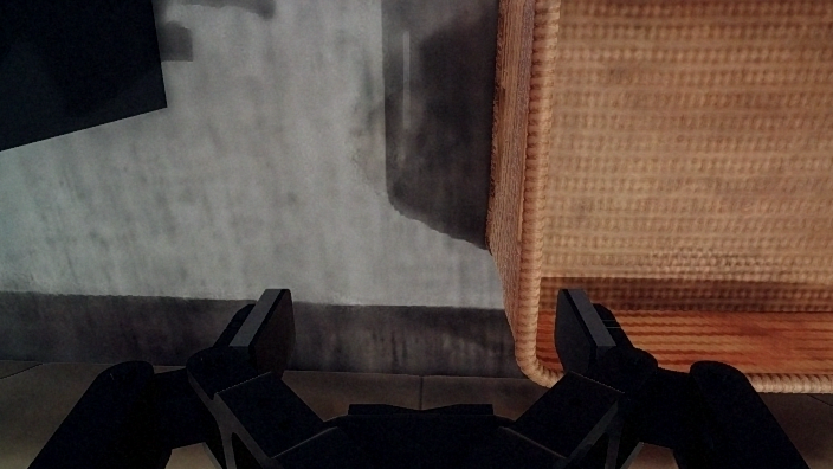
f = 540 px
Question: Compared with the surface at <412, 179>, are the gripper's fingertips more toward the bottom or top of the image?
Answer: bottom

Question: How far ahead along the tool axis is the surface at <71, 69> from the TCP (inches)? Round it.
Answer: 11

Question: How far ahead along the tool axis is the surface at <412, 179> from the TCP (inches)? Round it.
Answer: 16

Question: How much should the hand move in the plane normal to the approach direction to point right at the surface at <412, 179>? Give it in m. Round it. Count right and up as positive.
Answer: [-0.02, -0.06]

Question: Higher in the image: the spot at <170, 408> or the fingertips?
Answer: the fingertips

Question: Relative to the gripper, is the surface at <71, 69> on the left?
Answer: yes

